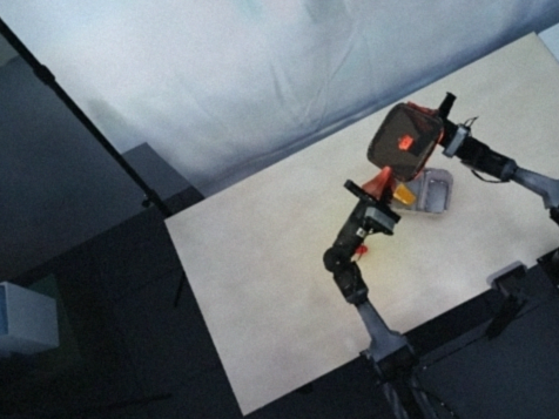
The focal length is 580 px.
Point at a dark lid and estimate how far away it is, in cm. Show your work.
Pixel: (417, 140)
Endpoints: (389, 167), (423, 110)
Span in pixels = sqrt((423 - 389)^2 + (167 - 110)^2) = 66 px
True span: about 14.4 cm
Depth = focal length * true span / span in pixels = 580 * 14.4 / 66 = 126.5 cm
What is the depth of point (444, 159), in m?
1.869
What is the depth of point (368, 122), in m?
1.946
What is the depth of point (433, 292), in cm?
173.8
